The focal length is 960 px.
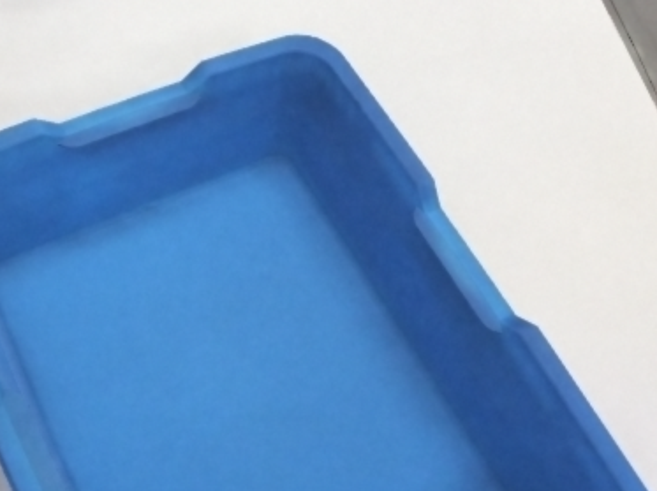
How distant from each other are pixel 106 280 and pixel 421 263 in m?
0.169

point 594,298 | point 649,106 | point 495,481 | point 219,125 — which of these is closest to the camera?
point 495,481

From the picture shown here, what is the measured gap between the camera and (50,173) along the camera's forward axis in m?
0.485

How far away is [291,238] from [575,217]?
7.01 inches

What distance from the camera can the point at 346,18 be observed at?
0.640 metres

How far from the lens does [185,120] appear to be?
512 millimetres

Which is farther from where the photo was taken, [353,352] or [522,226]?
[522,226]

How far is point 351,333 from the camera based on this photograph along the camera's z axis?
525 mm

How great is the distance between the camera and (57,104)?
57.0 cm

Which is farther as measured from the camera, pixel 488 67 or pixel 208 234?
pixel 488 67

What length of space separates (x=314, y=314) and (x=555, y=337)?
13.9 centimetres

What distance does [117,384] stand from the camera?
0.489m

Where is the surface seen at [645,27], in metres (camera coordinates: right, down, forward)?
(0.586, -0.403, 1.780)

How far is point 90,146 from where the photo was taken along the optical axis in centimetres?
48.8

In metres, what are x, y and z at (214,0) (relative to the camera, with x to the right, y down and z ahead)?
(-0.075, -0.161, 0.629)

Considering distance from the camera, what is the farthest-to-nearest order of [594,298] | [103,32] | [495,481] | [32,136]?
1. [103,32]
2. [594,298]
3. [495,481]
4. [32,136]

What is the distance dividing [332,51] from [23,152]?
170 millimetres

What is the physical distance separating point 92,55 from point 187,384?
0.738ft

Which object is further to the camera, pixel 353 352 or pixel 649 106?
pixel 649 106

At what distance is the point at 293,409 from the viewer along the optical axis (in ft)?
1.634

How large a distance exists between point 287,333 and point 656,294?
224mm

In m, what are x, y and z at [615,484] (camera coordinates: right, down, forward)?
(0.127, 0.106, 0.426)

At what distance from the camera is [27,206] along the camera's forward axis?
1.610 ft
